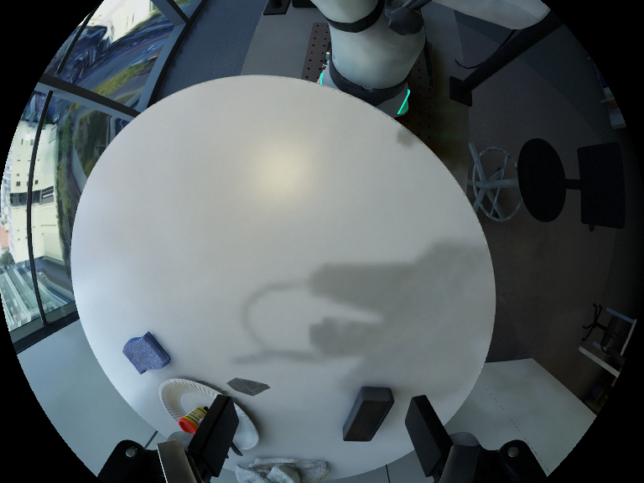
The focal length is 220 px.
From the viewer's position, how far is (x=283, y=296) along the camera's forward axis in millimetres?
270

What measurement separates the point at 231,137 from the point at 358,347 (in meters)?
0.319

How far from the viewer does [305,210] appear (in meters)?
0.254

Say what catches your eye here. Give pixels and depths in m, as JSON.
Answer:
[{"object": "blue sponge", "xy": [140, 354], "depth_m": 0.280}, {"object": "swivel chair", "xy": [547, 194], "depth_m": 0.627}, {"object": "black block", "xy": [375, 412], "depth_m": 0.266}]

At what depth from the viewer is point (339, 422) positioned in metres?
0.307

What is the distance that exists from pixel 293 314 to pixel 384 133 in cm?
24.8

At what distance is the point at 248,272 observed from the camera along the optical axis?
0.876 feet

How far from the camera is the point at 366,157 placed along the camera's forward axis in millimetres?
242

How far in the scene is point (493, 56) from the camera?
227 mm

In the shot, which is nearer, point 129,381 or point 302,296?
point 302,296

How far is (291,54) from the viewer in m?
0.403

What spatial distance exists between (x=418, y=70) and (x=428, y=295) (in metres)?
0.492

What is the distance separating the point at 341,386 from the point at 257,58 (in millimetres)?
706

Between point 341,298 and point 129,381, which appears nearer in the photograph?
point 341,298

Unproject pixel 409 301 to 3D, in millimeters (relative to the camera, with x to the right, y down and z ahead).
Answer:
(113, 77, 267)

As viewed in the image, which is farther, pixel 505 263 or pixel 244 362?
pixel 505 263

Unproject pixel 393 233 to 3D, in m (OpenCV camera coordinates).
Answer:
(0.084, -0.009, 0.255)

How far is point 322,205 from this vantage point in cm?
25.2
